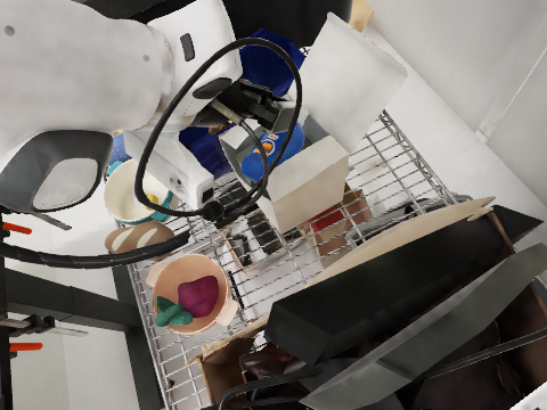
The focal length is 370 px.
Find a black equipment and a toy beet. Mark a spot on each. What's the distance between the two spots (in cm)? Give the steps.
Black equipment: at (357, 305), depth ≈ 29.8 cm
Toy beet: at (193, 300), depth ≈ 54.5 cm
Offset across the image ≈ 18.4 cm
Depth offset = 54.5 − 29.8 = 24.7 cm
Distance = √(offset across the image² + depth offset²) = √(18.4² + 24.7²) = 30.8 cm
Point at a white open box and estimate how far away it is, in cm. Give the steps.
Location: (341, 55)
Edges: (273, 224), (370, 40)
Apparent size = √((370 − 273)² + (224 − 40)²) = 208 px
True size ≈ 27.2 cm
Distance = focal length × true size / apparent size = 370 × 27.2 / 208 = 48.4 cm
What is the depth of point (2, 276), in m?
0.665
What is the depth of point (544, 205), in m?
1.249
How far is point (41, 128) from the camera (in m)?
0.256
